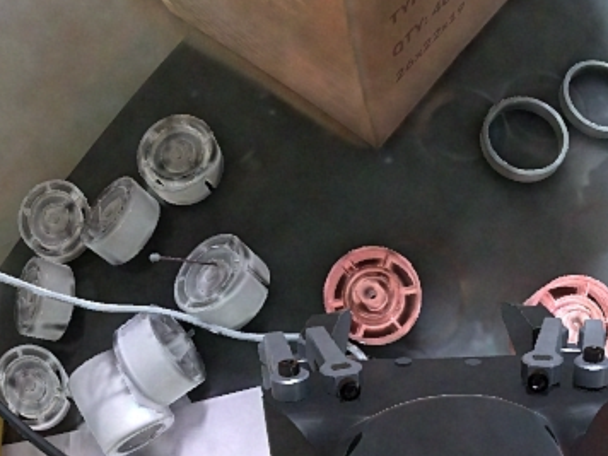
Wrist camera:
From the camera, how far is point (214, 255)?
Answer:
Looks like 12.0 inches.
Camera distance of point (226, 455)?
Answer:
11.1 inches from the camera.
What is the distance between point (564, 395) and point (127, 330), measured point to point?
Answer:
Around 9.0 inches, point to point.
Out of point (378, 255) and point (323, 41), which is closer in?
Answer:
I'd say point (323, 41).
